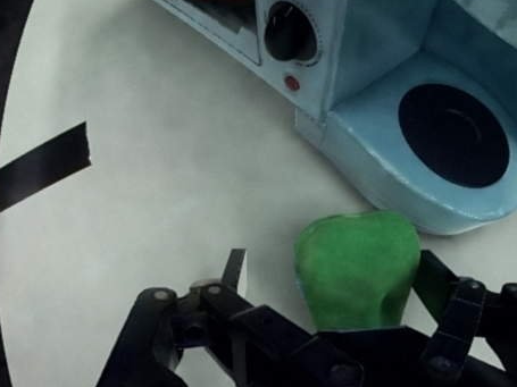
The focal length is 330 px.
Q1. Does the direction the gripper faces take it within 0.05 m of the point at (480, 165)?
A1. no

Q2. Relative to the gripper's current aim, how far over and up or down is the light blue toy appliance located at (419, 47) in m? Just the number. Use signs: + is right and up.
A2. (+0.084, +0.132)

Q3. Do I correct left or right to get aligned with the point at (440, 159)?
A3. right

Q4. How far in front of the end effector tip, along its axis, is the light blue toy appliance located at (419, 47) in m? Just the number.
A4. 0.088

Q5. Quick sanity check: is the point at (108, 82) closer than 0.36 m to the end effector tips?
A5. yes

Q6. What's the approach-axis offset to the point at (440, 159) from the fingertips in m? Just the number.
A6. 0.023

Q7. How far must I push the gripper forward so the fingertips line up with the point at (480, 165) in m? Just the number.
A7. 0.022

Q8. wrist view, fingers at the point at (440, 159), up or down?
A8. up

